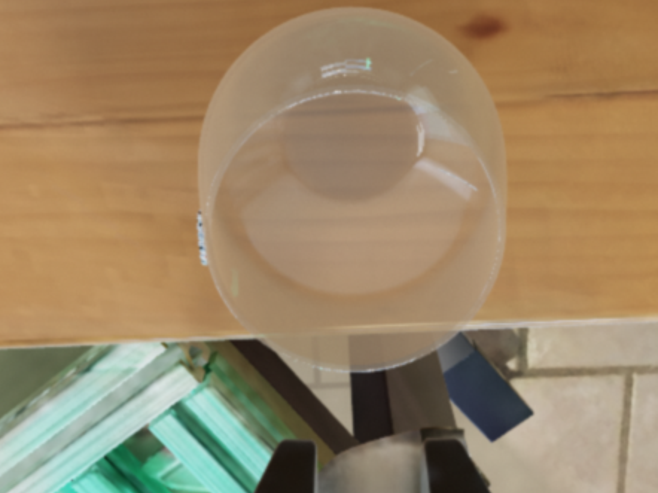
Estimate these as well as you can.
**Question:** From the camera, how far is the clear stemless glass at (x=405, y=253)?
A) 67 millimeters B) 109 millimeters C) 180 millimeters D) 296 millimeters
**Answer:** D)

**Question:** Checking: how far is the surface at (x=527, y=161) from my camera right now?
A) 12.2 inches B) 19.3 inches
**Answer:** A)

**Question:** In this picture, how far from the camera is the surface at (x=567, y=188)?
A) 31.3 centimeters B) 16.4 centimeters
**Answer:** A)

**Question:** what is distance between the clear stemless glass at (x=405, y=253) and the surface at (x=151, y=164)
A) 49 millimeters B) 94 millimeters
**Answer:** B)

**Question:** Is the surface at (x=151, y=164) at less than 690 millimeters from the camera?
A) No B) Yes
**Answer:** B)

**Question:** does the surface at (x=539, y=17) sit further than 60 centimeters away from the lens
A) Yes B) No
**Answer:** B)

